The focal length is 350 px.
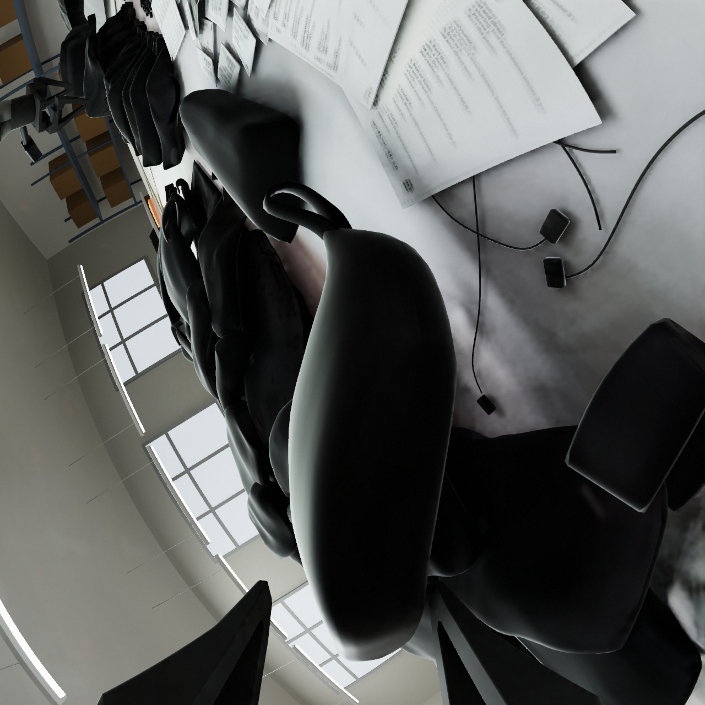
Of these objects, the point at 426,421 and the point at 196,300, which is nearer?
the point at 426,421

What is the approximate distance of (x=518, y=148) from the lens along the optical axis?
8.2 centimetres

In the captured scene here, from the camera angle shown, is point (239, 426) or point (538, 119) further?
point (239, 426)

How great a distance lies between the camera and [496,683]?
0.150 feet

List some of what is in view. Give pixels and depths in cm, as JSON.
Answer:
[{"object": "black block", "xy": [550, 224], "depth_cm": 8.8}, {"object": "white sachet", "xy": [231, 71], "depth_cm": 18.6}, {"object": "black pouch", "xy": [403, 339], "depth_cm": 8.7}]

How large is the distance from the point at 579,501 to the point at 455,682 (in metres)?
0.072

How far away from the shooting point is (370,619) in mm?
85

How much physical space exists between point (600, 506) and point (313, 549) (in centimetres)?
7.6

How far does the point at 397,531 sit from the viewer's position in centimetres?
8.4

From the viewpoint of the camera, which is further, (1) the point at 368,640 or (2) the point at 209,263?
(2) the point at 209,263

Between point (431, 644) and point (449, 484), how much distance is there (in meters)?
0.203

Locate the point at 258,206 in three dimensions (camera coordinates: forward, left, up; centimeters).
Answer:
(19.5, 5.8, 9.0)

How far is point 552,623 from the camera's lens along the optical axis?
67 mm

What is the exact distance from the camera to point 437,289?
0.344ft

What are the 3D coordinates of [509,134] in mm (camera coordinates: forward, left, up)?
(81, -47, 65)

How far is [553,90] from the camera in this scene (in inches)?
2.41

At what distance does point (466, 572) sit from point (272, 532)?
9.97 inches

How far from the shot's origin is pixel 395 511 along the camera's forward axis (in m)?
0.083
